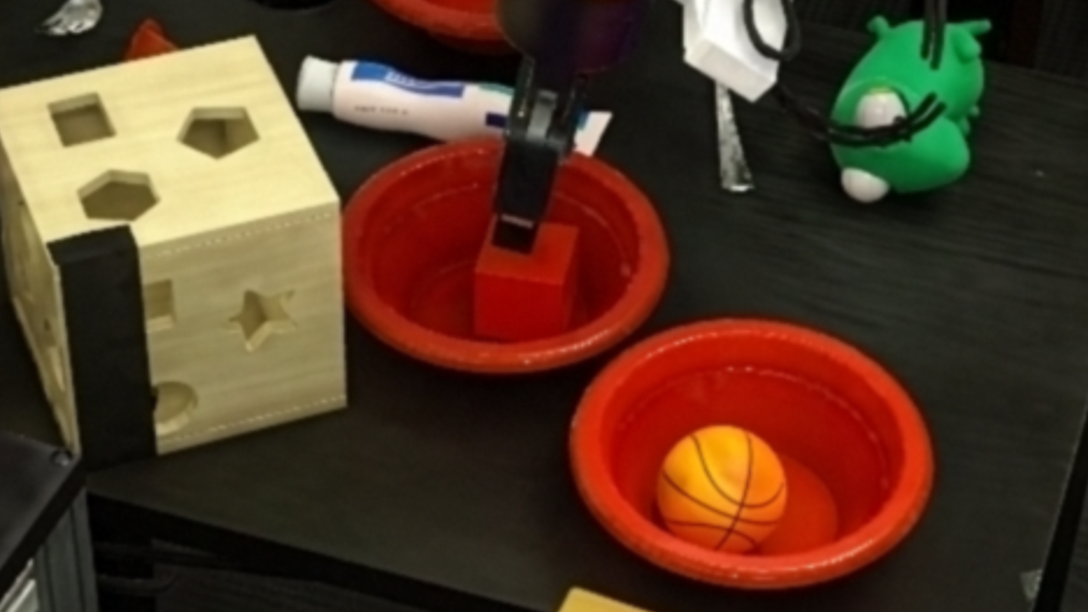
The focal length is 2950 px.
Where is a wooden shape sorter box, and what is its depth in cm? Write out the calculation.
Location: (154, 171)
Opposite edges: (134, 61), (215, 439)
Span in the image = √((215 − 134)² + (439 − 61)²) = 387 px
True span ≈ 19.5 cm
Distance from the camera = focal length × true span / span in the image = 2950 × 19.5 / 387 = 148.6 cm
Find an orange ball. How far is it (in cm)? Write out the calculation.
Location: (747, 482)
Opposite edges: (657, 489), (785, 489)
Span in the image = 785 − 657 = 128 px
True span ≈ 6.1 cm
Distance from the camera = focal length × true span / span in the image = 2950 × 6.1 / 128 = 140.6 cm
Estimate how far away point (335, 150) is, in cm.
166.5
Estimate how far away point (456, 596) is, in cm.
142.8
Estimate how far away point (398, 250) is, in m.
1.568
